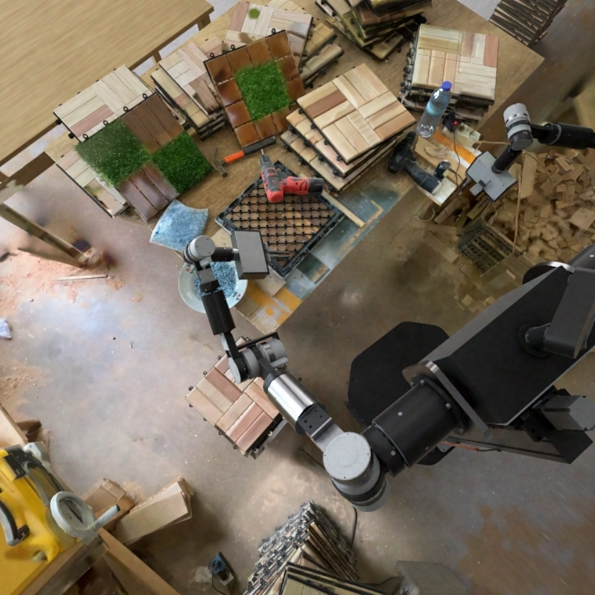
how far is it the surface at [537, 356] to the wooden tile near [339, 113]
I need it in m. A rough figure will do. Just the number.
1.0
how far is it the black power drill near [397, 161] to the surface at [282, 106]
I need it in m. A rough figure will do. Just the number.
0.4
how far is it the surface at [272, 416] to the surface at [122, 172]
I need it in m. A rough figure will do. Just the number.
0.9
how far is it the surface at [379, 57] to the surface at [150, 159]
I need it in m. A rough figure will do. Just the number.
0.9
